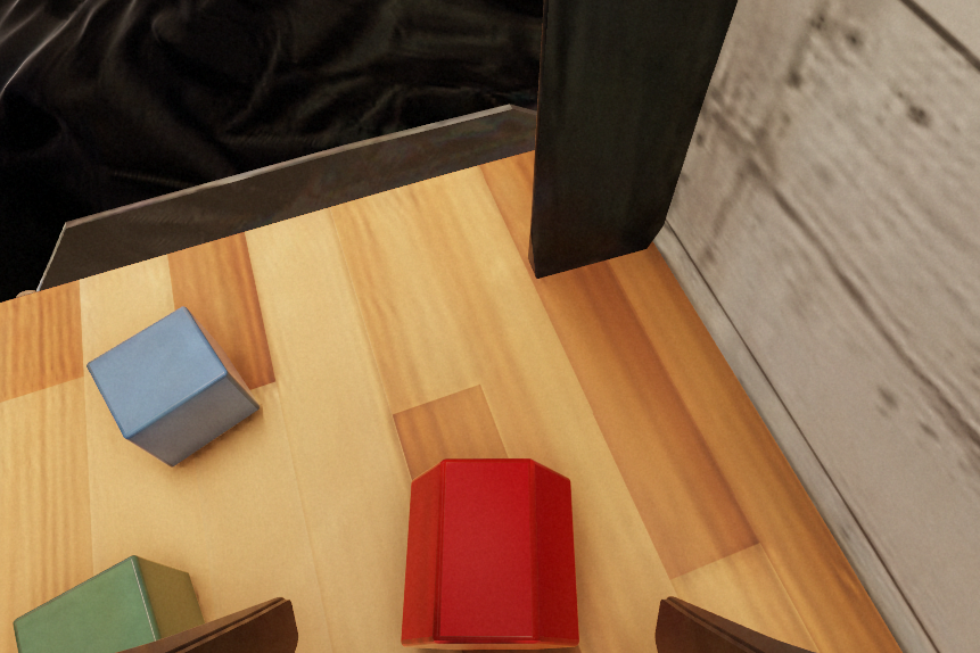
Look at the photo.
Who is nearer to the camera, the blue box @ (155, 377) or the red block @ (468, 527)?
red block
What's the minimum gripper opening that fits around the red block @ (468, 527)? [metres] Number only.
0.04
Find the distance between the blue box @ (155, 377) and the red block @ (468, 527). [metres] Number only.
0.10
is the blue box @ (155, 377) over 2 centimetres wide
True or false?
true
